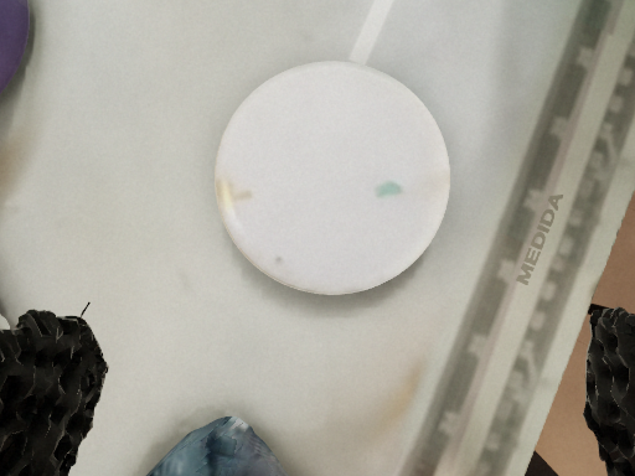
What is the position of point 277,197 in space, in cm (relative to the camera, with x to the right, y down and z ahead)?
(-1.1, -1.2, 12.8)

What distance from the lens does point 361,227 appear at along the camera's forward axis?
0.13 m

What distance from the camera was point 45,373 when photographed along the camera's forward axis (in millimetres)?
68

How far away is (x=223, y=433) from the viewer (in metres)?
0.13

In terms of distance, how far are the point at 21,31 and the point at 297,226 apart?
0.356 ft

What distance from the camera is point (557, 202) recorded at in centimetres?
14.1

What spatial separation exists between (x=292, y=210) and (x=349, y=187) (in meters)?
0.02

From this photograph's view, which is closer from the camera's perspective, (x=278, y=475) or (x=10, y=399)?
(x=10, y=399)

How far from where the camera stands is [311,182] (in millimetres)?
127

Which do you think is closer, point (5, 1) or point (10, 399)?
point (10, 399)

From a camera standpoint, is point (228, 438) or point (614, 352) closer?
point (614, 352)

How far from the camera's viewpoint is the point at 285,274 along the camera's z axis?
12.8cm

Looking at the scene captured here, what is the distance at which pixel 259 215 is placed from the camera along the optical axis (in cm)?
12.8

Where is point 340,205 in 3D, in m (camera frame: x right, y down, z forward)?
(0.007, -0.010, 0.127)

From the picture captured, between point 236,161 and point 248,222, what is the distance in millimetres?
18

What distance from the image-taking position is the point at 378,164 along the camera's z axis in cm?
12.7

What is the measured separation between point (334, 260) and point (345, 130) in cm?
3.7
